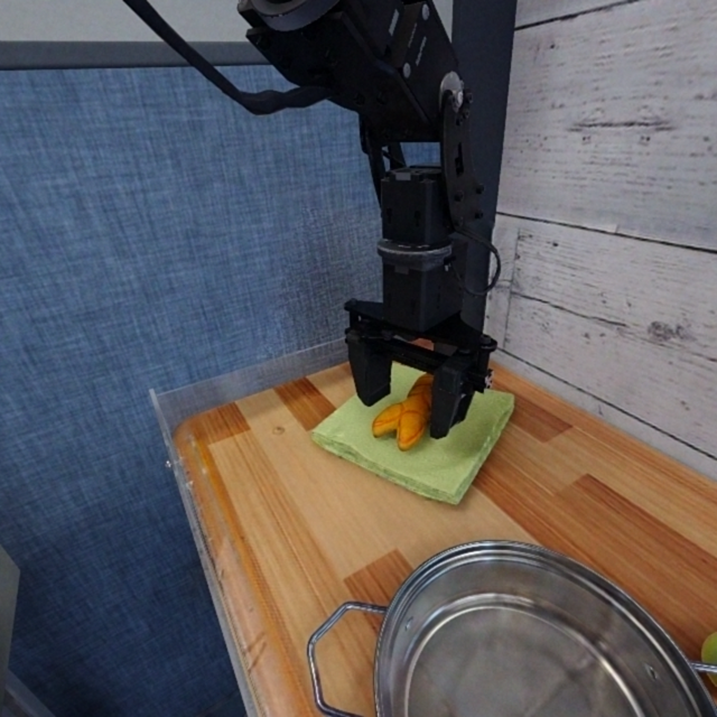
Along the viewing direction, how far away is the point at <184, 111>? Use a full sentence.
Answer:
Relative to the camera, the point at <184, 111> sits at a depth of 294 millimetres.
Say the depth of the point at <98, 263>. Use a full sentence.
Answer:
The distance from the camera to the point at <98, 263> comes out to 304 millimetres.
The point at <493, 102>: less than 100 millimetres from camera?
Answer:
No
How far off is the point at <638, 649> from the point at <198, 241>? Use a full sentence.
Answer:
A straight line from the point at <198, 241> to the point at <638, 649> would be 350 millimetres long.
